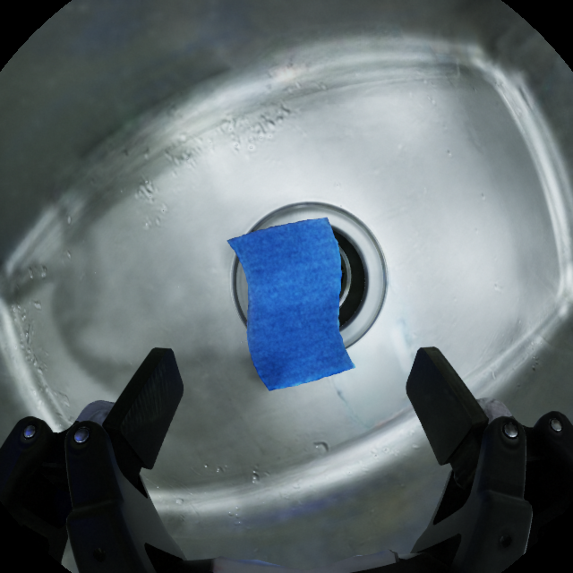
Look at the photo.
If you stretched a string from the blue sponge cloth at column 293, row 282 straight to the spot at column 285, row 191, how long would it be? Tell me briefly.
approx 69 mm
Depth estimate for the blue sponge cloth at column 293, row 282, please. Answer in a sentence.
It's roughly 161 mm from the lens.
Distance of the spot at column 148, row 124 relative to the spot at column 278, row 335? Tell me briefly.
Close to 191 mm.
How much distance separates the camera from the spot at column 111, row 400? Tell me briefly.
Looks like 181 mm.
